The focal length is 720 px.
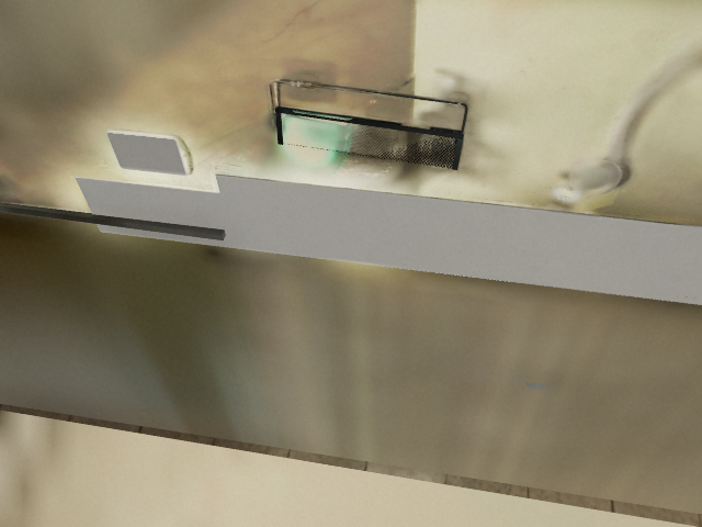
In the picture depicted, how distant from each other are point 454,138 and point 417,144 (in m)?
0.053

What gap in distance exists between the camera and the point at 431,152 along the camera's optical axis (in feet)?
3.274

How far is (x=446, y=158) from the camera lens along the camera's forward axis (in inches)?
39.44

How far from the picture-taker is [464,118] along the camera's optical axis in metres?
0.938

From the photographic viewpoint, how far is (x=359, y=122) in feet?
3.200

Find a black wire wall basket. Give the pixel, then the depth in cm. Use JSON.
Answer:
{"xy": [353, 121], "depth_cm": 97.6}

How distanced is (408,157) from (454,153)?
0.066m

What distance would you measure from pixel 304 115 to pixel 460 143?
215mm

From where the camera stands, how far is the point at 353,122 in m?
0.977

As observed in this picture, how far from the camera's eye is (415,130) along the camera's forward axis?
968mm

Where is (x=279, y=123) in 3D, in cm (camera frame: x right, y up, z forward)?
(-10.0, 19.5, 100.4)

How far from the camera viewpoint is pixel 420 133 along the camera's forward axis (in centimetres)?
97.0

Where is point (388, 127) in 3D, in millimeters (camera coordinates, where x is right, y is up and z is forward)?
(51, 183, 973)

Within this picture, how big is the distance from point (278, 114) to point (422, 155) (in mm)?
209

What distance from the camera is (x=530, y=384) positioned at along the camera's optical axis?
1454mm
